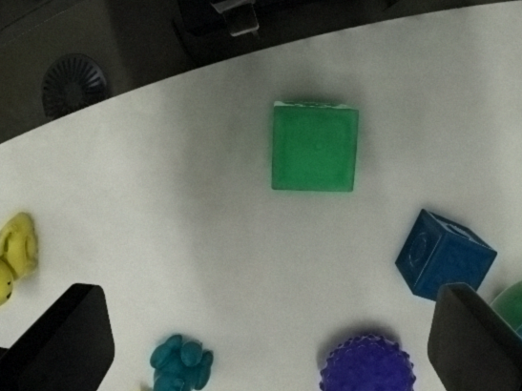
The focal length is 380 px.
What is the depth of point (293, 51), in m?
0.279
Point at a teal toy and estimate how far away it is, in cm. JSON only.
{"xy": [167, 363], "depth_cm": 31.4}
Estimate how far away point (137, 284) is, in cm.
33.0
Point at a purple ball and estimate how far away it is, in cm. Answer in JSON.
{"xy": [364, 390], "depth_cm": 26.4}
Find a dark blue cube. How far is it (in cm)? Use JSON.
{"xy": [455, 247], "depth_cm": 25.6}
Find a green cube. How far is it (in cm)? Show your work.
Position in the image: (326, 142)
Edge pixels: (273, 145), (356, 148)
Apparent size = √((356 − 273)² + (148 − 145)²) = 83 px
Real size ≈ 5.3 cm
Distance = focal length × real size / apparent size = 380 × 5.3 / 83 = 24.3 cm
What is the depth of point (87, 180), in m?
0.308
